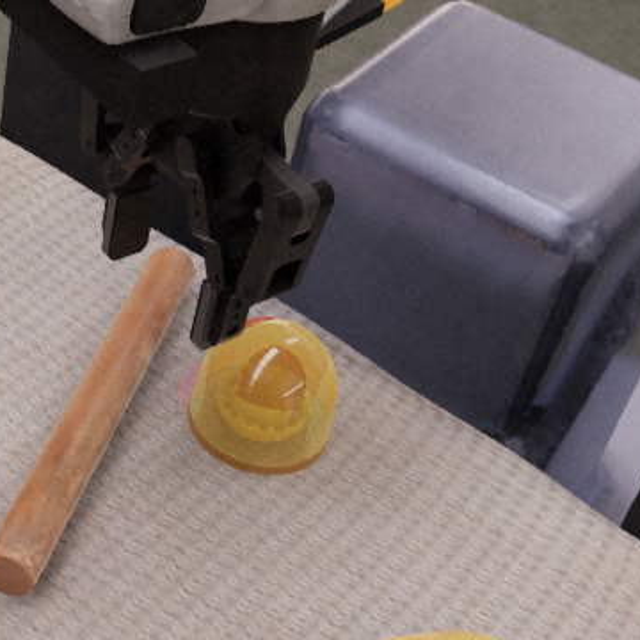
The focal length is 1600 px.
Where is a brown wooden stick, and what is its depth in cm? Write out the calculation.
Position in the image: (144, 326)
Opposite edges: (65, 407), (112, 433)
Apparent span = √((112 − 65)² + (433 − 407)²) = 54 px
Real span ≈ 2.6 cm
Distance from the camera = focal length × real span / apparent span = 1600 × 2.6 / 54 = 77.0 cm
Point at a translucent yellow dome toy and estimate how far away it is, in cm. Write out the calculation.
Position in the image: (255, 395)
Opposite edges: (206, 449), (328, 353)
Apparent span = √((328 − 206)² + (449 − 353)²) = 155 px
Real span ≈ 7.6 cm
Distance from the camera = focal length × real span / apparent span = 1600 × 7.6 / 155 = 78.5 cm
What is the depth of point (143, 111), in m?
0.56
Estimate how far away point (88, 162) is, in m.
1.08
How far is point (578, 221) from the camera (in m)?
0.93
